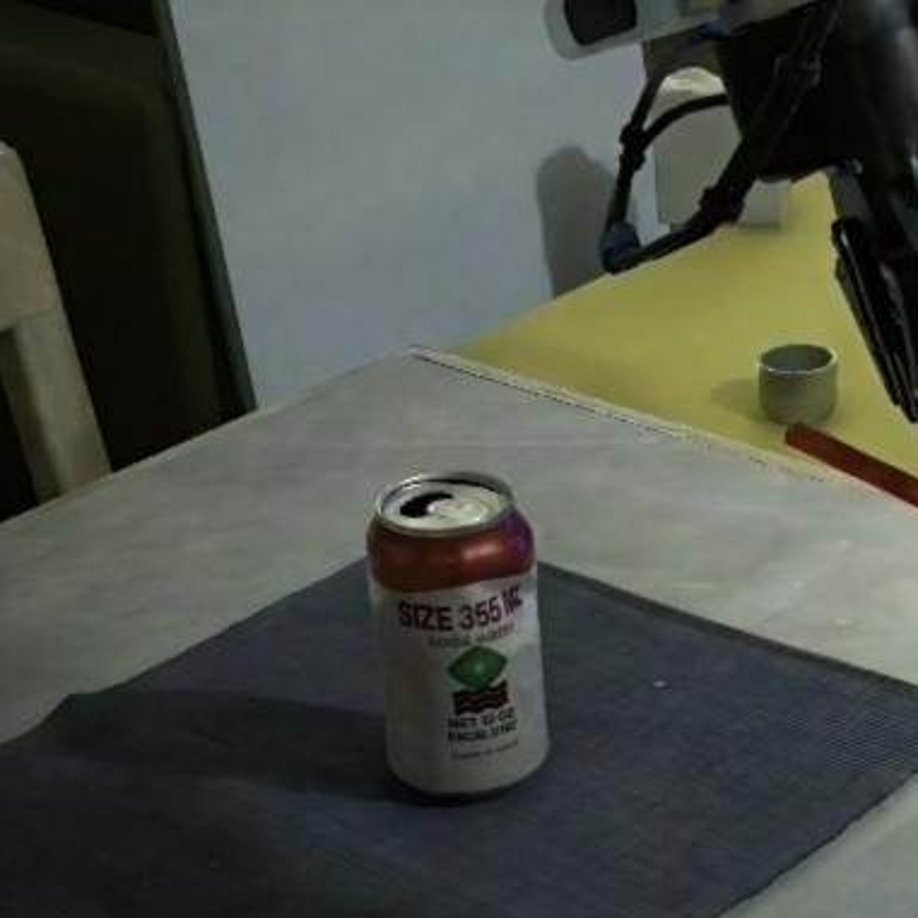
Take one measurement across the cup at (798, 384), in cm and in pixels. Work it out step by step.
Real size ≈ 6.2 cm
Edge pixels: (758, 384), (838, 384)
Size in pixels = 838 - 758 = 80 px
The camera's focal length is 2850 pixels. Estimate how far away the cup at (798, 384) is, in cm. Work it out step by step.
Distance = focal length * real size / size in pixels = 2850 * 6.2 / 80 = 220.9 cm
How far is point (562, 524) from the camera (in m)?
1.380
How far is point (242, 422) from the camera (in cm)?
149.9
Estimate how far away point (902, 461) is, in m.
2.154
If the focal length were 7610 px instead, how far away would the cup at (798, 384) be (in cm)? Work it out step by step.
Distance = focal length * real size / size in pixels = 7610 * 6.2 / 80 = 589.8 cm
